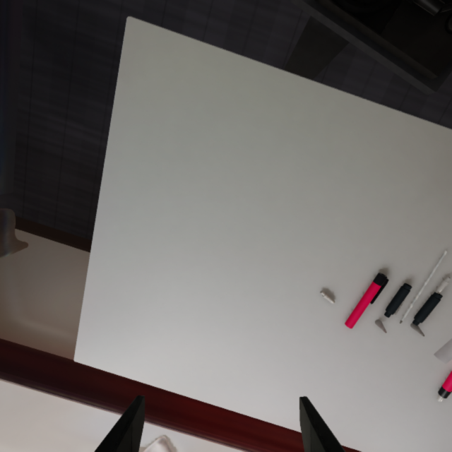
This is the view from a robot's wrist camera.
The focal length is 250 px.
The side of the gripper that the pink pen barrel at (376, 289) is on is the right.
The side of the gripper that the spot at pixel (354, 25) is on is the right.
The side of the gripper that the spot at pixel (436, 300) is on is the right.
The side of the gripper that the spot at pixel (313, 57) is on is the right.
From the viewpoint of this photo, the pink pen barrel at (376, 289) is twenty-nine centimetres away.
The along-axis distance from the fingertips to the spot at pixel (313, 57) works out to twenty-five centimetres.
